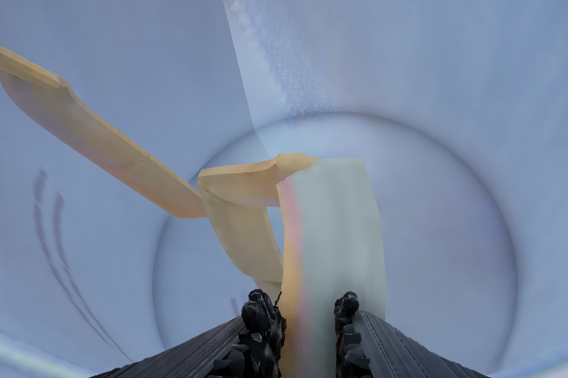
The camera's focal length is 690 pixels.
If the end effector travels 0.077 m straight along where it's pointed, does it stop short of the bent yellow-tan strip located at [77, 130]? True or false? true
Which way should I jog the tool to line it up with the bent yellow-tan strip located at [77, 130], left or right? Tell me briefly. Pretty sure it's left.
